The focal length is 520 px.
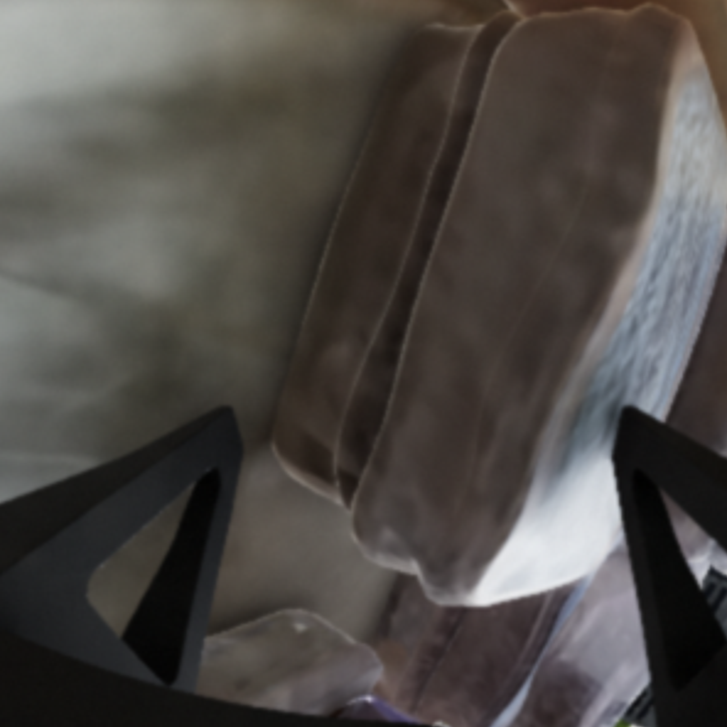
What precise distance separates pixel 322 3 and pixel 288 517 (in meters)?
0.15

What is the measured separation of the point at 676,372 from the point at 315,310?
10.5cm

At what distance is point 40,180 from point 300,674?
15.4 cm

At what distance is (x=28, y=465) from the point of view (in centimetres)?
9.8

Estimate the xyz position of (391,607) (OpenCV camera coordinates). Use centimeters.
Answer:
(1.1, 12.1, 23.8)

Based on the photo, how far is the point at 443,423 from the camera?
103mm

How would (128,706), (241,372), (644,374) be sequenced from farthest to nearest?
1. (241,372)
2. (644,374)
3. (128,706)

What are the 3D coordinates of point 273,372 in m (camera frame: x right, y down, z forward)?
(-0.024, 0.003, 0.139)

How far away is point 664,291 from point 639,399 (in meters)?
0.03

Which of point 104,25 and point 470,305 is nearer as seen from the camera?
point 104,25

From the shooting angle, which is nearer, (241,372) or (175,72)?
(175,72)

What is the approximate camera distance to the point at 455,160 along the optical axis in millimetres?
111

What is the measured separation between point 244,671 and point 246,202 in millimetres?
138

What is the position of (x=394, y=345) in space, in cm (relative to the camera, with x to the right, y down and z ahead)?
(0.7, -0.4, 11.7)

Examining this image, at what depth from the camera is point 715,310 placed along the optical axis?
0.511ft

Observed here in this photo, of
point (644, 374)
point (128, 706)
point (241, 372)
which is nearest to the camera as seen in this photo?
point (128, 706)

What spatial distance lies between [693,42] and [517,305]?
0.07 metres

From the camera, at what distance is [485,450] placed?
3.60 inches

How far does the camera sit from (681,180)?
0.09 metres

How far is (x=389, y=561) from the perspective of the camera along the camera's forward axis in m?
0.12

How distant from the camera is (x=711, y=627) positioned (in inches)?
3.06

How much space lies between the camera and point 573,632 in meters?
0.18
